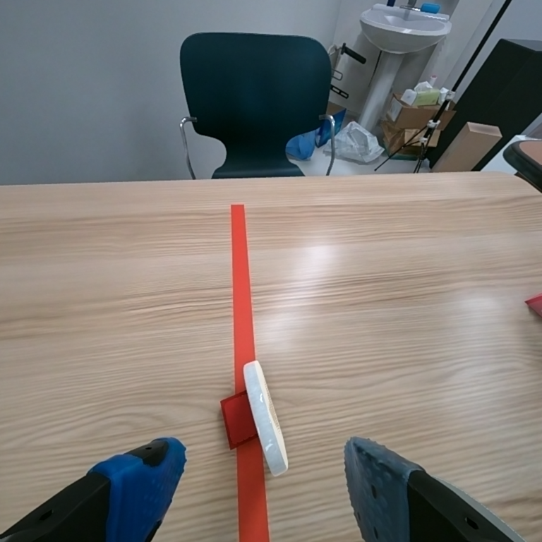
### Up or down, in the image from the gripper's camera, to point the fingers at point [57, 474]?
Down.

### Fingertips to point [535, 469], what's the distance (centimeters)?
Approx. 25 centimetres.

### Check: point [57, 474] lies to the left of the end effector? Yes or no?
Yes.

